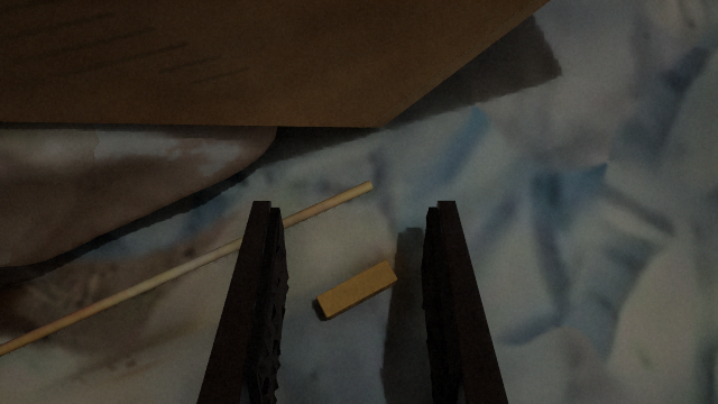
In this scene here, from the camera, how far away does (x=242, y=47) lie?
10.9cm

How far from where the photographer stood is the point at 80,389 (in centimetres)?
15.9

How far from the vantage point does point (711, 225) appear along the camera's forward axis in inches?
6.67

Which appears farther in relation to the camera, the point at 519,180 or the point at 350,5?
the point at 519,180

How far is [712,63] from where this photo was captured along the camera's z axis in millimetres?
181

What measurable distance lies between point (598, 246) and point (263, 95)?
98 millimetres

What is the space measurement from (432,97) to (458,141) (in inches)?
0.59

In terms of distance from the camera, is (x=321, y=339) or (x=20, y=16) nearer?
(x=20, y=16)

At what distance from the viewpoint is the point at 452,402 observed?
4.52 inches

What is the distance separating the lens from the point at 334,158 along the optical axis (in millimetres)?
174

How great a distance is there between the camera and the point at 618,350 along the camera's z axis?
0.530 feet

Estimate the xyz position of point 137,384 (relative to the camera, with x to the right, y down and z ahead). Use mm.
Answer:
(-56, 46, 159)

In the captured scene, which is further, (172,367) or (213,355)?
(172,367)

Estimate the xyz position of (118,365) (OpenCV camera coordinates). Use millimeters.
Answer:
(-61, 41, 161)

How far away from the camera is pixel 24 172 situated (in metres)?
0.11

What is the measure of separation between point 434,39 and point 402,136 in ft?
0.14

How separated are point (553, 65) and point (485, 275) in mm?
64
